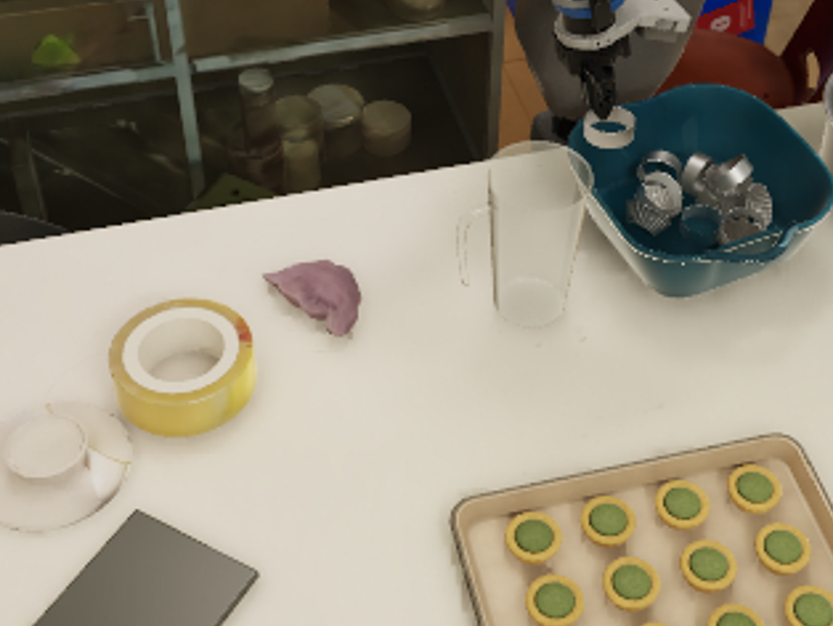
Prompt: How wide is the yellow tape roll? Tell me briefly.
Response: Best guess: 0.13 m.

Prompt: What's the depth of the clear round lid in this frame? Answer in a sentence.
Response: That's 1.23 m.

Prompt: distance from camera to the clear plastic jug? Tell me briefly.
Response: Roughly 1.36 m from the viewpoint.

